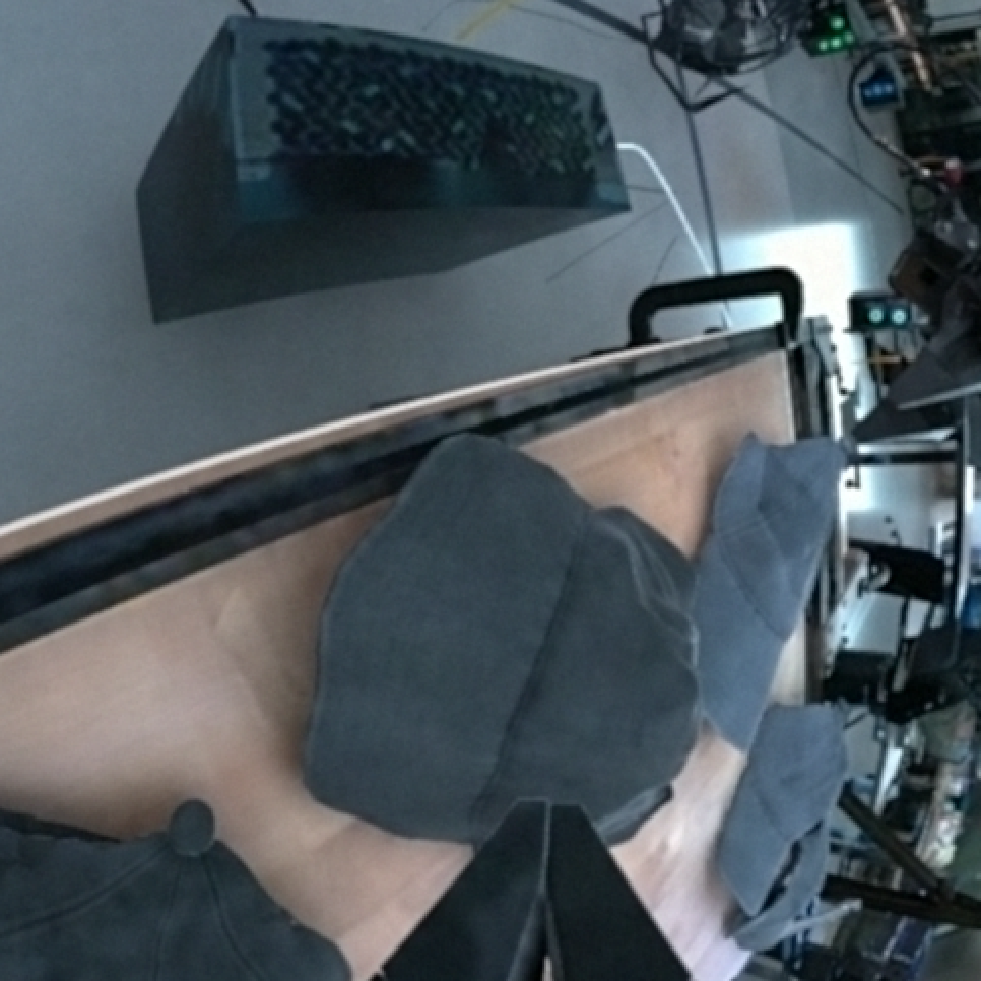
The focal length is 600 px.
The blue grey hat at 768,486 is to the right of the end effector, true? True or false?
true
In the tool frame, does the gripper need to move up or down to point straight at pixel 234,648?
down
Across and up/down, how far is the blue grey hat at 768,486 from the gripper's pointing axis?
5.3 inches to the right, 0.8 inches down
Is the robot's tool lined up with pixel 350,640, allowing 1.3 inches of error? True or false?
false
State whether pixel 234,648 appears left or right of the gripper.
left
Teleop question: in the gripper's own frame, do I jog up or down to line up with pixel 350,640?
down
